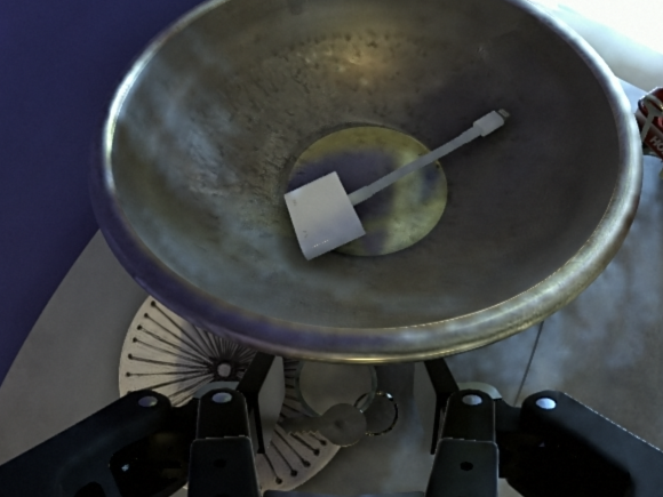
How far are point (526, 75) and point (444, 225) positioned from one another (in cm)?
8.4

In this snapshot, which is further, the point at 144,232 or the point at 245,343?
the point at 144,232

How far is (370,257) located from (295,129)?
0.084m

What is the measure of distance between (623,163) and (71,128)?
0.251 metres

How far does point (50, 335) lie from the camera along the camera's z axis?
157mm

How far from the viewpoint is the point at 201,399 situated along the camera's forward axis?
0.084 metres

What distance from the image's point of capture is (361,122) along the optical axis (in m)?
0.199

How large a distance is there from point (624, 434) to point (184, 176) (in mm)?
172

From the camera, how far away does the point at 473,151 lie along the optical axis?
0.174 metres

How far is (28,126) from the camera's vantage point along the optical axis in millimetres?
142

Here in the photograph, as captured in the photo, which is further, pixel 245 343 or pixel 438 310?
pixel 438 310

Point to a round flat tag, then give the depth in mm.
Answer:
(345, 400), 127 mm

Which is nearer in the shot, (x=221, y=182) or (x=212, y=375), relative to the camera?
(x=212, y=375)

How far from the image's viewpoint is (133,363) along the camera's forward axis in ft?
0.461

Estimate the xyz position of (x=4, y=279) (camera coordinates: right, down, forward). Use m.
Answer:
(-0.187, 0.021, 0.157)

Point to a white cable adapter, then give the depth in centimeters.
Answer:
[316, 213], 15.7 centimeters

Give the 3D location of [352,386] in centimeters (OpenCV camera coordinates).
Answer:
(0.7, 5.0, 12.9)

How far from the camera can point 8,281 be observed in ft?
0.526

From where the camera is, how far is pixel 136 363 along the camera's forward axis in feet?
0.460
